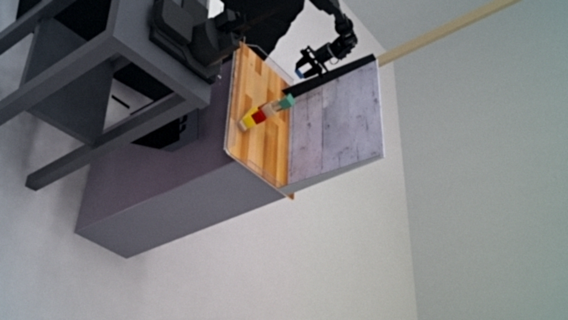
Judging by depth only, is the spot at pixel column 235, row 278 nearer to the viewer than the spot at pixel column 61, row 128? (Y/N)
N
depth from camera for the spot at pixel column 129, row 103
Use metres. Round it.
2.5
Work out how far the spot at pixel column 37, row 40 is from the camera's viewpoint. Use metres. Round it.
1.8
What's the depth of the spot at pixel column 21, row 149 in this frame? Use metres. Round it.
2.0
